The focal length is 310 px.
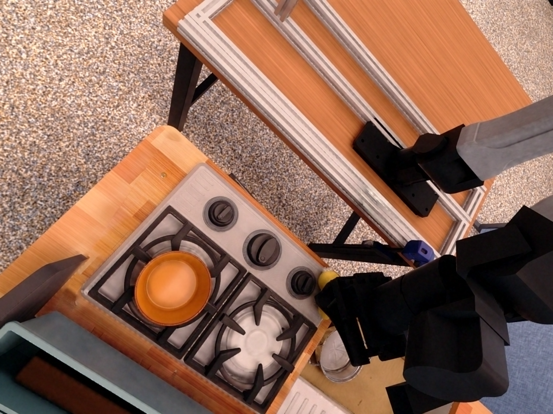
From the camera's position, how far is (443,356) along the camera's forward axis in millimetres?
237

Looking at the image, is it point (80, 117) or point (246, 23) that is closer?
point (246, 23)

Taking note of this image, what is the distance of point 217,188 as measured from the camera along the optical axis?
426mm

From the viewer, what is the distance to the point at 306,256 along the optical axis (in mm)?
469

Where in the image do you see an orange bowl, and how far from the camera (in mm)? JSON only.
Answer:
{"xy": [169, 290], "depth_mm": 370}

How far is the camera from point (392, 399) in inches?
11.78

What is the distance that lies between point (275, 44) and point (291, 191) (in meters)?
0.614

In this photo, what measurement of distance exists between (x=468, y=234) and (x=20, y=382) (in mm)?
1577

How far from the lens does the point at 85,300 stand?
1.199 ft

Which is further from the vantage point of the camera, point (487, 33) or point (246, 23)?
point (487, 33)

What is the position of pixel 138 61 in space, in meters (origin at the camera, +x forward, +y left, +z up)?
(0.924, 0.414, 0.438)

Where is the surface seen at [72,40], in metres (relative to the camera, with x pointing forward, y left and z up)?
(0.862, 0.570, 0.467)

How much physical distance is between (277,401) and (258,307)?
149mm

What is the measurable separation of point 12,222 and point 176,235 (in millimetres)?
662

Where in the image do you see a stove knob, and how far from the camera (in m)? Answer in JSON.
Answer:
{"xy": [257, 249], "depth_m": 0.427}

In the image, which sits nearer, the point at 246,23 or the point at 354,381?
the point at 246,23

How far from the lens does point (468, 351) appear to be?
0.230 meters

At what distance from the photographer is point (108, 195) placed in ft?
1.265

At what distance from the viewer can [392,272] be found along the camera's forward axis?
1.207 m
